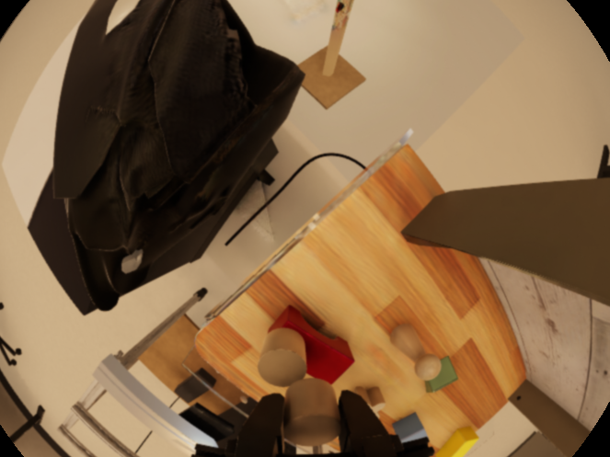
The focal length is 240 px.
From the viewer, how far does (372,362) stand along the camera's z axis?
0.630ft

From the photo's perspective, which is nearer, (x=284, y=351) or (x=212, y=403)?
(x=284, y=351)

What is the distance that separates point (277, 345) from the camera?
13.1 cm

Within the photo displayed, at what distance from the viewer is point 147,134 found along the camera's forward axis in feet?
0.577

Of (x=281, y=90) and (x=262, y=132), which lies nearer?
(x=281, y=90)

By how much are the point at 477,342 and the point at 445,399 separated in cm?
7.9

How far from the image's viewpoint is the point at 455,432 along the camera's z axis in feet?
0.670

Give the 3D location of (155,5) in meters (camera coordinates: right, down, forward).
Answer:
(-0.169, -0.259, 0.158)

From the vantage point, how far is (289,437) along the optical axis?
86mm

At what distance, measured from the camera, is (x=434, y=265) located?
0.613 feet

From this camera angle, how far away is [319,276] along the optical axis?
18.5 centimetres

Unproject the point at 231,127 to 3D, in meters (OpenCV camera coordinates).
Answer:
(-0.058, -0.081, 0.178)

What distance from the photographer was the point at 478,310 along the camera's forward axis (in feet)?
0.631

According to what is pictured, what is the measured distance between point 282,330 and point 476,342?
20.9 centimetres

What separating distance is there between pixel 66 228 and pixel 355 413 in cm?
38.9

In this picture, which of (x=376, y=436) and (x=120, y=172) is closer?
(x=376, y=436)
